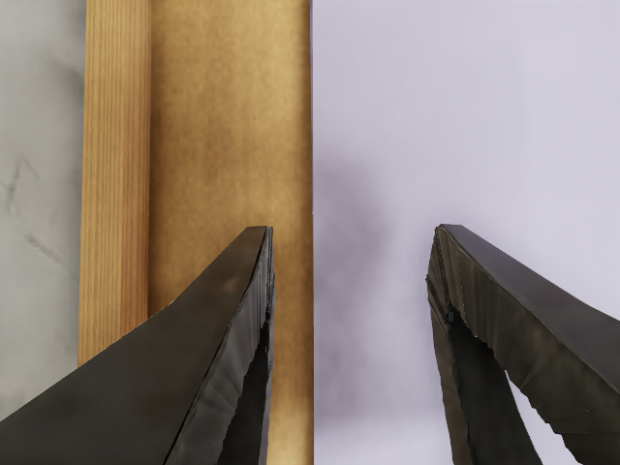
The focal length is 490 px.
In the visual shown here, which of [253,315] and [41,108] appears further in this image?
[41,108]

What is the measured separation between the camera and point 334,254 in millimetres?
108

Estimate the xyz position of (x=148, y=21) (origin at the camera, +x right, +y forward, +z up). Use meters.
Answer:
(-0.037, 0.113, 0.049)

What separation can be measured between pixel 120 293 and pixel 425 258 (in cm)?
6.4

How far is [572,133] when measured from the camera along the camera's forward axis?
112 millimetres

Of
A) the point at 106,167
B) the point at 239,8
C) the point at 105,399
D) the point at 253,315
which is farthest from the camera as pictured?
the point at 239,8

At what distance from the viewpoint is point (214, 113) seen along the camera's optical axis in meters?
0.11

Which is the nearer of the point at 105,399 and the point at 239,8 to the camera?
the point at 105,399

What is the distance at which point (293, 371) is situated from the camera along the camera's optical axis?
11.1 cm

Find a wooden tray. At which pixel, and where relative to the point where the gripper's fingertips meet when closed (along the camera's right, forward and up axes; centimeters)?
[112,71], offset (-4.7, 0.6, 3.7)

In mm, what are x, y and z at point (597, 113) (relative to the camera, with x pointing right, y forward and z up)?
(67, 112, 28)

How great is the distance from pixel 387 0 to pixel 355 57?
0.62 inches

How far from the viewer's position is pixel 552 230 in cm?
11.0

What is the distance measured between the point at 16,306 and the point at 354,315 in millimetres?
82

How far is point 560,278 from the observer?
109 millimetres

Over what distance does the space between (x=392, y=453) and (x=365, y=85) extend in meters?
0.08

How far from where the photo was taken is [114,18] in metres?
0.10

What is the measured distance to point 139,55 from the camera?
0.349 ft
